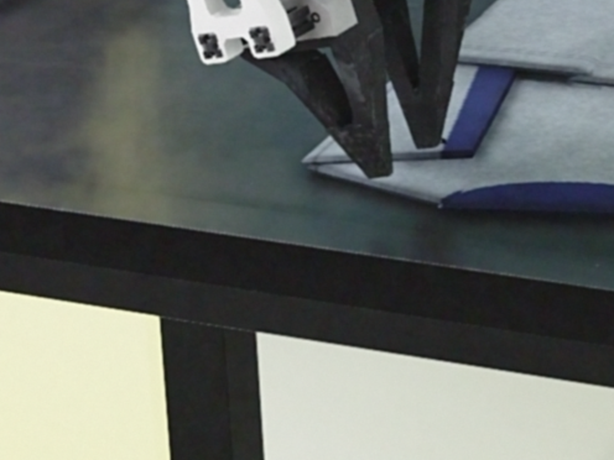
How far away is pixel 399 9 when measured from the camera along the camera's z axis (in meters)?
1.444

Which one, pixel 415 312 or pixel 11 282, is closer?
pixel 415 312

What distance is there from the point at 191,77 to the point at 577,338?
0.302 m

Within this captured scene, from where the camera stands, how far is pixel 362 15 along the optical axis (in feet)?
4.485

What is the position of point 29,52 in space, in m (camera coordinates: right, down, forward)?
(-0.135, -0.086, 1.633)

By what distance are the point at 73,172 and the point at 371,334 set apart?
152 mm

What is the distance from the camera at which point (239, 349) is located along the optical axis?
2.302 metres

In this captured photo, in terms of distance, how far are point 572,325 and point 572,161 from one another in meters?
0.115

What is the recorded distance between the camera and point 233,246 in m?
1.425

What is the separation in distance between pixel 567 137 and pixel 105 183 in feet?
0.672

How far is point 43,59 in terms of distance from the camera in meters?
1.623

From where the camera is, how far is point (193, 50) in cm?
162.5

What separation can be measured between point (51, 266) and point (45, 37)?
13.8 centimetres

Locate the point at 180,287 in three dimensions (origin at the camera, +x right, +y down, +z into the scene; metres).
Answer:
(-0.058, 0.026, 1.544)

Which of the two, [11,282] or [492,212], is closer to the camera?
[492,212]

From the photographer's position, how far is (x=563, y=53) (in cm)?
155.8

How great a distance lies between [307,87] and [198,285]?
17.1 cm

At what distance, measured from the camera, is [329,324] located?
151.5 centimetres

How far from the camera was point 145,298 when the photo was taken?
1.555 m

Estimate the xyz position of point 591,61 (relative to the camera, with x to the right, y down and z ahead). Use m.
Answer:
(0.131, -0.078, 1.549)

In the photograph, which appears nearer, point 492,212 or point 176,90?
point 492,212
